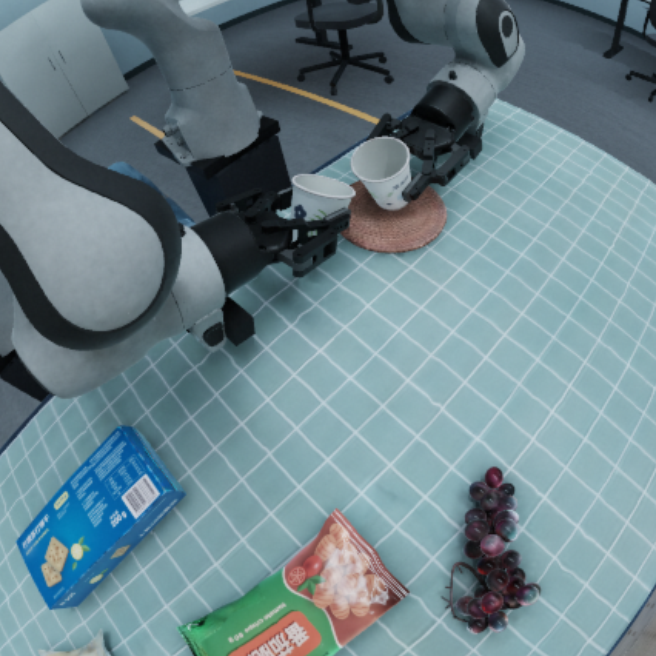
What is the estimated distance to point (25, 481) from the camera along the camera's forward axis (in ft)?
1.297

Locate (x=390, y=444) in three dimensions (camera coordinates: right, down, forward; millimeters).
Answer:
(60, 112, 370)

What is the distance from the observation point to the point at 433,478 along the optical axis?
349 mm

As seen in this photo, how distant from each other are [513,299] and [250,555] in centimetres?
39.8

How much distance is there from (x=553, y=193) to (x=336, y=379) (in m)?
0.434

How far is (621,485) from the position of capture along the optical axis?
0.306 metres

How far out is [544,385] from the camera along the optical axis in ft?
1.233

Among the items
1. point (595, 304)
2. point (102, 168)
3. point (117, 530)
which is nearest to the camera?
point (102, 168)

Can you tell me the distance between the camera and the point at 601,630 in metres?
0.236

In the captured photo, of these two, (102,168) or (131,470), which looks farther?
(131,470)

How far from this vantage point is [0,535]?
358mm

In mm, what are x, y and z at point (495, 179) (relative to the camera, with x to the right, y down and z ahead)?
(251, -228, 540)

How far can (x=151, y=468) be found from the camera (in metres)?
0.339

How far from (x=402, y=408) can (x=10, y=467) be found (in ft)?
1.745

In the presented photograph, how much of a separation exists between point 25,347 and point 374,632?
14.73 inches

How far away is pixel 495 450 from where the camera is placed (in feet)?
1.153

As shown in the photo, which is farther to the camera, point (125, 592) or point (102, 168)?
point (125, 592)

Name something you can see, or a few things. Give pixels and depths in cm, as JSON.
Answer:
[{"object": "white paper cup", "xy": [387, 180], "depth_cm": 43.4}, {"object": "dark red grapes", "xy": [498, 584], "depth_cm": 25.6}, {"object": "blue cookie box", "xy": [73, 544], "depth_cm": 30.3}]
